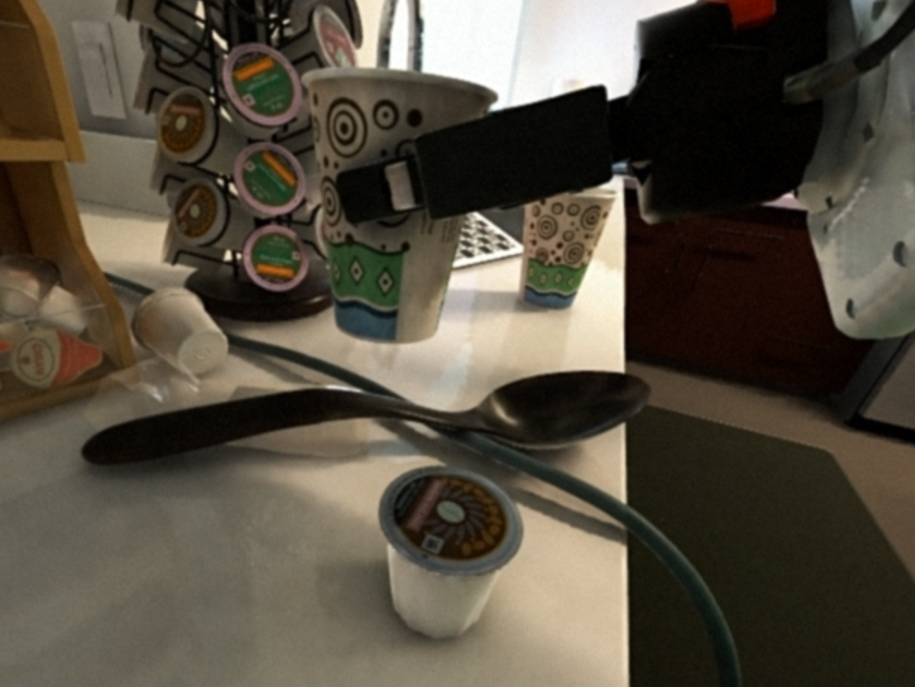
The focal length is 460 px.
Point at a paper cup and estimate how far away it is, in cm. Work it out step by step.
Location: (575, 230)
Endpoints: (523, 227), (592, 256)
Span in the image = sqrt((592 - 523)^2 + (256 - 227)^2) = 75 px
Physical span ≈ 7.3 cm
Distance from the camera = focal length * physical span / span in the image = 460 * 7.3 / 75 = 44.8 cm
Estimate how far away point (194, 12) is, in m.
0.32
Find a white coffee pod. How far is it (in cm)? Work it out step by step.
Location: (434, 587)
Endpoints: (441, 466), (469, 626)
Span in the image = sqrt((469 - 441)^2 + (626 - 466)^2) = 162 px
Physical span ≈ 5.7 cm
Distance from the camera = focal length * physical span / span in the image = 460 * 5.7 / 162 = 16.2 cm
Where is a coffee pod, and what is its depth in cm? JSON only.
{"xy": [174, 333], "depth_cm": 28.9}
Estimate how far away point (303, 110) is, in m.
0.37
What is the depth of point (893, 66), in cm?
12.1
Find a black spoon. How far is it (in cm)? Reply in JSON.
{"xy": [546, 425], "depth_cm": 28.5}
